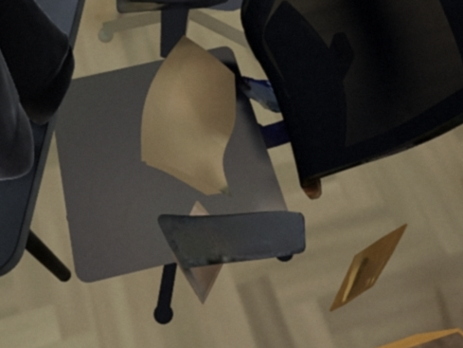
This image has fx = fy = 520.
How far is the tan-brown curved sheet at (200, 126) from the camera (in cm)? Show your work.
Physical size ≈ 25.2 cm
Edges: (174, 176), (230, 70)
Size in the image = sqrt((230 - 174)^2 + (176 - 70)^2) = 120 px
Distance = focal length * physical size / size in the image = 520 * 25.2 / 120 = 109.2 cm
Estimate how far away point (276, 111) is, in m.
1.124
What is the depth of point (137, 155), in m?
1.135
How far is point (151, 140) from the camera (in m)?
1.013
